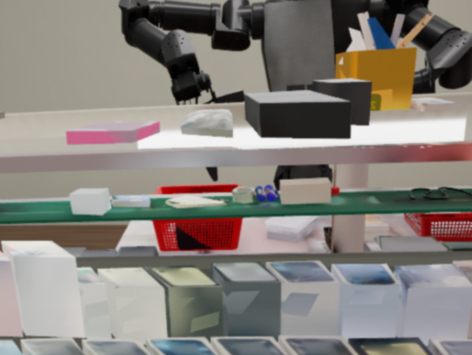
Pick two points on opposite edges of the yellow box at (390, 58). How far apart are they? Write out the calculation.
Actual size: about 10.9 cm
Endpoints: (348, 47), (415, 65)
Size in pixels = sqrt((415 - 348)^2 + (65 - 47)^2) = 69 px
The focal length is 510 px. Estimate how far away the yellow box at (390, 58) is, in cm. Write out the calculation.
Depth = focal length * actual size / size in pixels = 510 * 10.9 / 69 = 80.6 cm
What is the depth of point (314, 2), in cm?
139.9
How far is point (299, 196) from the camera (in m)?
1.041
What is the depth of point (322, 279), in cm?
82.6
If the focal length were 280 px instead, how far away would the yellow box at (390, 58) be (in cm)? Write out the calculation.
Depth = focal length * actual size / size in pixels = 280 * 10.9 / 69 = 44.2 cm
